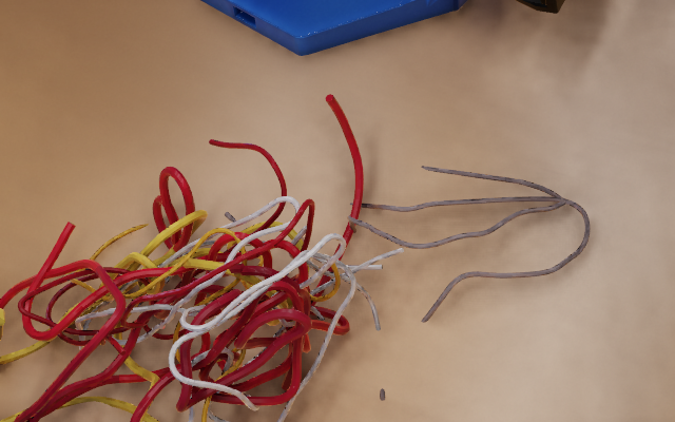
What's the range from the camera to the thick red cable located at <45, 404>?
Approximately 0.436 metres.

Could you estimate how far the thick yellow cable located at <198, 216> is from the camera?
Approximately 0.475 metres.

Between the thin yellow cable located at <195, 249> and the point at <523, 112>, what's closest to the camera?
The thin yellow cable located at <195, 249>.

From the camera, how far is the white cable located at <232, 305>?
Approximately 0.406 metres.

